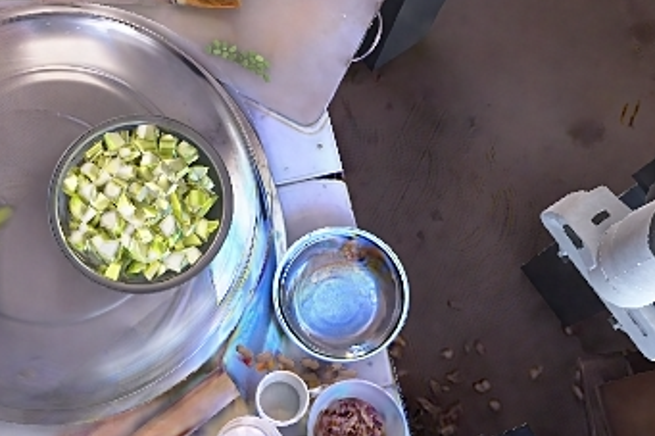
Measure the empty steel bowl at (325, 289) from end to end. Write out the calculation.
Real span ≈ 18.4 cm
Endpoints: (340, 226), (340, 363)
Apparent span = 363 − 226 = 137 px
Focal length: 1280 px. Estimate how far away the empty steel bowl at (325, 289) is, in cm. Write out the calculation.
Depth = focal length × real span ÷ apparent span = 1280 × 18.4 ÷ 137 = 171.9 cm
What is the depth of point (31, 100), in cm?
178.6
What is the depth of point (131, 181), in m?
1.675
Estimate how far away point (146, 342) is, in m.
1.698
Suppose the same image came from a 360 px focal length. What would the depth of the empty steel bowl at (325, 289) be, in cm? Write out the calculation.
Depth = focal length × real span ÷ apparent span = 360 × 18.4 ÷ 137 = 48.4 cm
